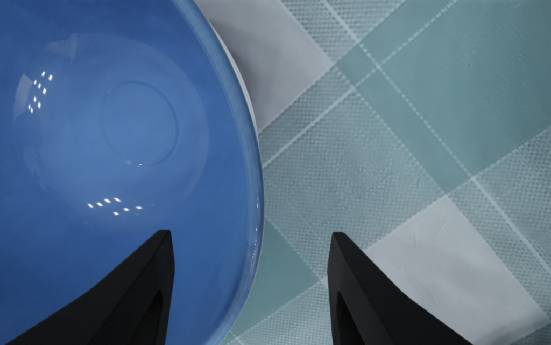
Looking at this photo, what's the depth of point (27, 167) (inches)? 8.5
Tell me the distance between point (338, 48) and point (296, 156). In inches, please. 2.0
what depth is point (249, 232) at
In inches, please. 4.8
Camera-to-point (338, 48) range (inches)? 7.3
Depth estimate for point (201, 338), please. In inches, please. 5.6
